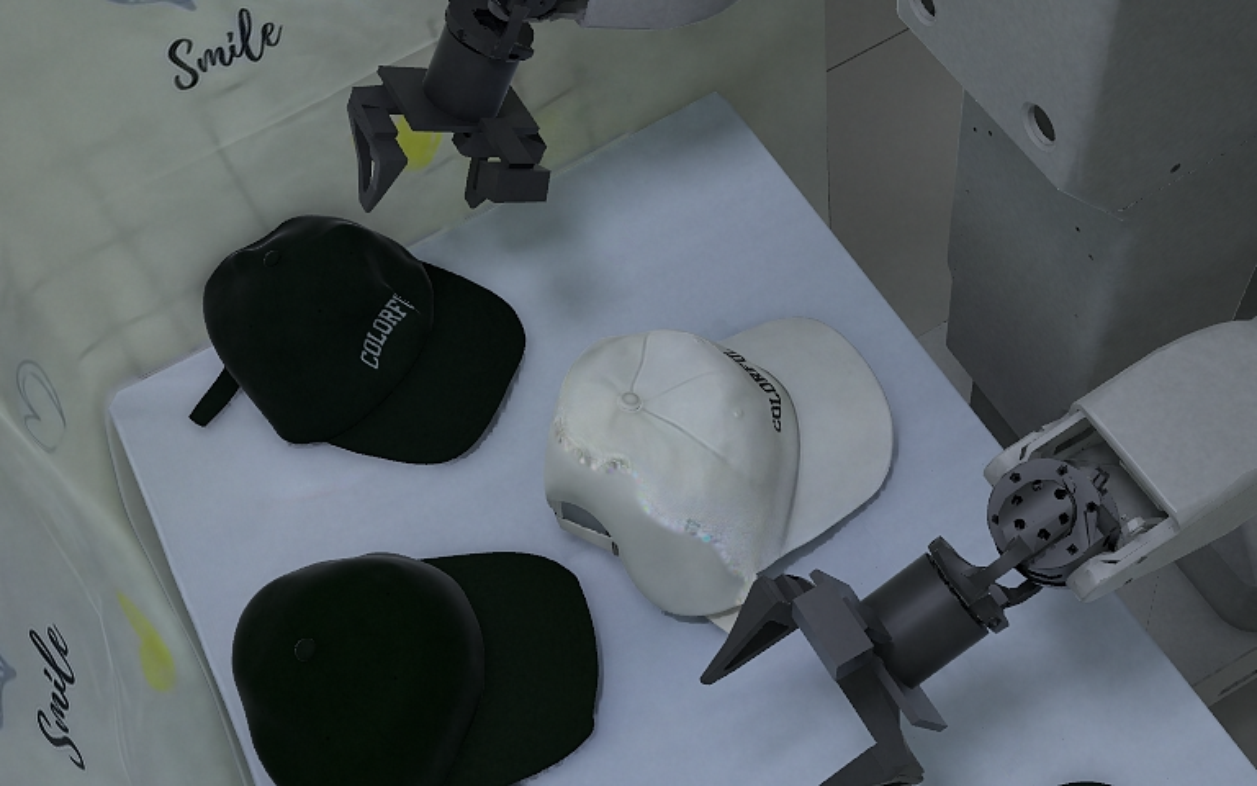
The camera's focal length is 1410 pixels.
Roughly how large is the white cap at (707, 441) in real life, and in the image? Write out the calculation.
Physical size ≈ 24.3 cm
Edge pixels: (599, 546), (828, 325)
Size in pixels = √((828 - 599)² + (546 - 325)²) = 318 px
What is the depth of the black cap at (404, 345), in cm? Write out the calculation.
Physical size ≈ 25.8 cm
Edge pixels: (203, 310), (518, 366)
Size in pixels = √((518 - 203)² + (366 - 310)²) = 320 px
Depth = focal length · physical size / size in pixels = 1410 · 25.8 / 320 = 113.7 cm
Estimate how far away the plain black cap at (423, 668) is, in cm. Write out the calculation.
Physical size ≈ 25.2 cm
Edge pixels: (232, 668), (598, 668)
Size in pixels = 598 - 232 = 366 px
Depth = focal length · physical size / size in pixels = 1410 · 25.2 / 366 = 97.1 cm
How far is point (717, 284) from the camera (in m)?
1.164
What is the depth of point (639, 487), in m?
0.913
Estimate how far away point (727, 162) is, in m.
1.224
